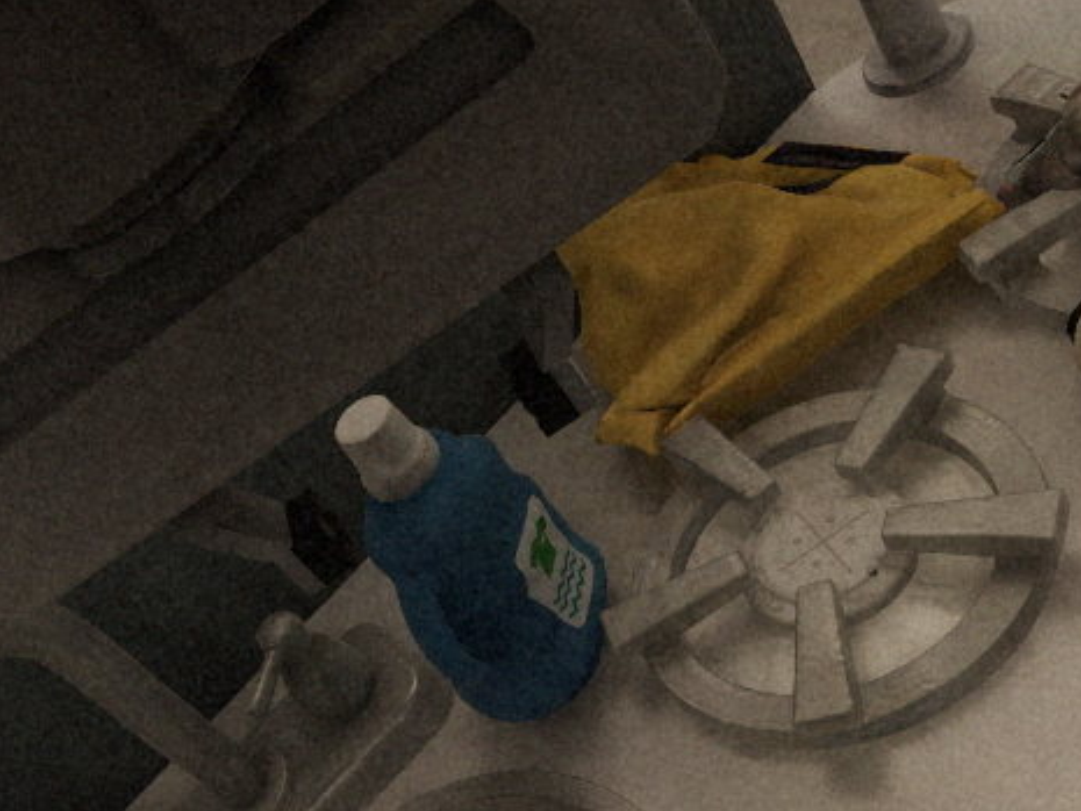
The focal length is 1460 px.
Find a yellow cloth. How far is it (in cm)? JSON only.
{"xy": [705, 270], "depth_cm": 50.2}
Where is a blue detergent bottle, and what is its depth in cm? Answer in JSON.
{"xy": [470, 586], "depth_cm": 43.7}
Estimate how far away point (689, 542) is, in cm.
48.9
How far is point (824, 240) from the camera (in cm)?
48.9
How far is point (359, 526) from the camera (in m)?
0.579
